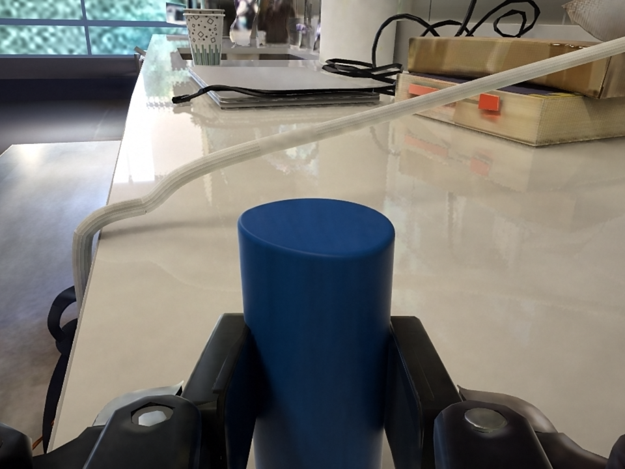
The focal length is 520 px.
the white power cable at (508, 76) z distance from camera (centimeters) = 33
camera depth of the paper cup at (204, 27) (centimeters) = 112
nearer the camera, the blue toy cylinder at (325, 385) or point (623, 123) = blue toy cylinder at (325, 385)
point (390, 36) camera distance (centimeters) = 120
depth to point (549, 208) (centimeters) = 34
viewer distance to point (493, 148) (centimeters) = 49
